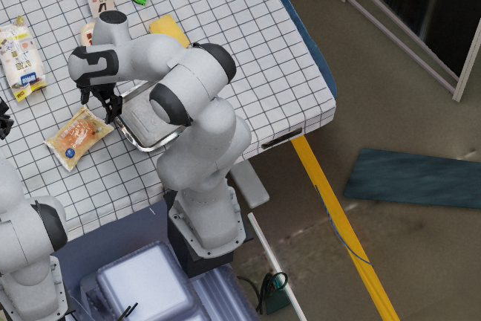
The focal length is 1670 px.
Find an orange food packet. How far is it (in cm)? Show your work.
Location: (80, 125)
Edge pixels: (56, 156), (97, 117)
Apparent size = √((97 − 56)² + (156 − 117)²) = 57 px
Real size ≈ 15.5 cm
Depth = focal length × real size ÷ apparent size = 1670 × 15.5 ÷ 57 = 454.1 cm
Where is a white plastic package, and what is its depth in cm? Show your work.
Location: (16, 56)
Edge pixels: (2, 64), (37, 51)
Apparent size = √((37 − 2)² + (64 − 51)²) = 37 px
Real size ≈ 10.3 cm
Depth = focal length × real size ÷ apparent size = 1670 × 10.3 ÷ 37 = 464.9 cm
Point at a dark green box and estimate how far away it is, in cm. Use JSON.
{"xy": [277, 303], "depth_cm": 503.5}
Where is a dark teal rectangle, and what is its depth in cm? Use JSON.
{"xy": [447, 184], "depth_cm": 519.6}
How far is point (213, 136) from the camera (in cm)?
380.7
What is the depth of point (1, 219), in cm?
364.2
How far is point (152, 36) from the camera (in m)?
3.827
